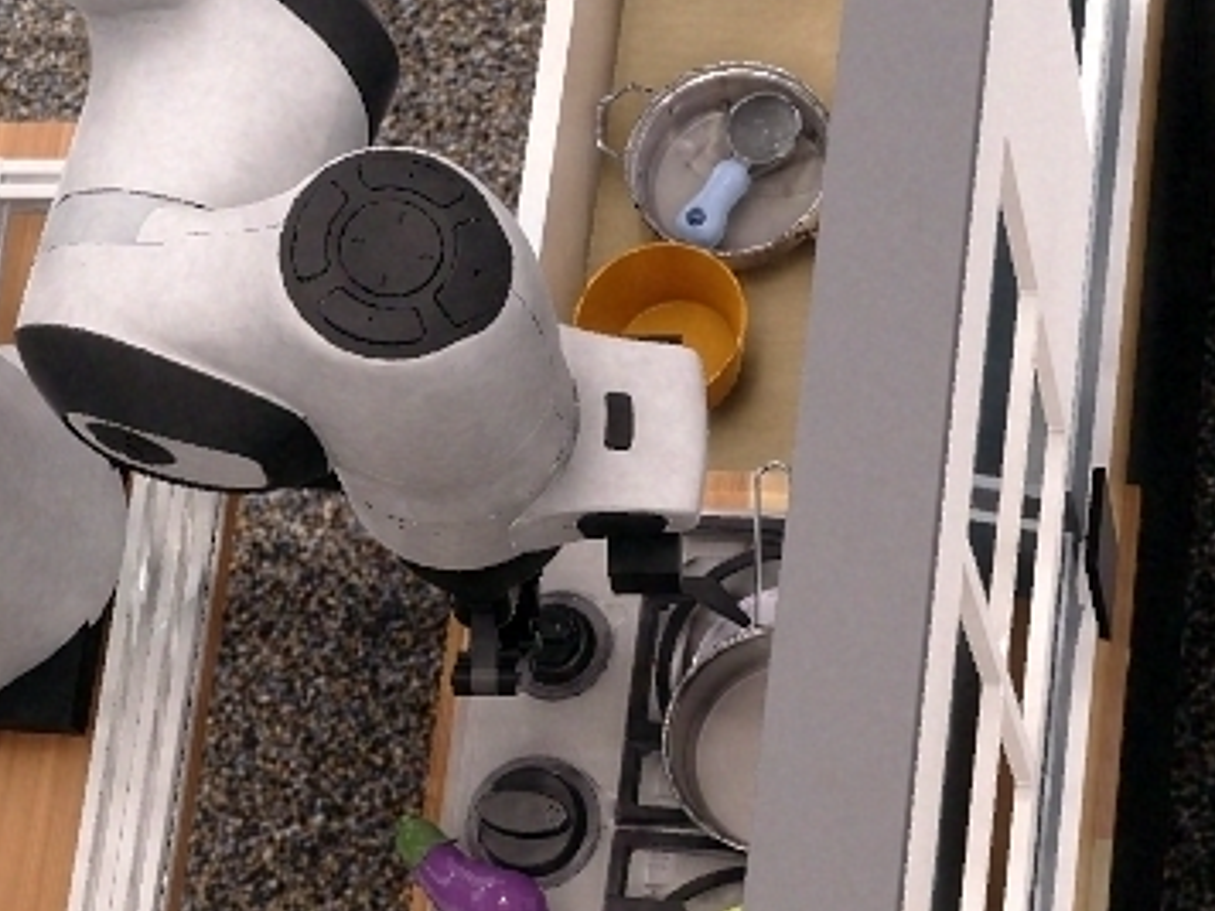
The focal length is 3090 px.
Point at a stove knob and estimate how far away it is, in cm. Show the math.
Position in the image: (554, 820)
Endpoints: (475, 822), (586, 822)
Size in the image = 586 - 475 = 111 px
Real size ≈ 4.7 cm
Distance = focal length × real size / size in the image = 3090 × 4.7 / 111 = 130.8 cm
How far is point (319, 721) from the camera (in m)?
1.939
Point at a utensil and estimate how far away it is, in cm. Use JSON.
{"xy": [759, 124], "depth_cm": 147.7}
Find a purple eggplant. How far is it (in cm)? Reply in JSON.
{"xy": [513, 905], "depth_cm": 126.3}
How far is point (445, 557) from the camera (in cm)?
108.3
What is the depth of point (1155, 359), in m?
1.448
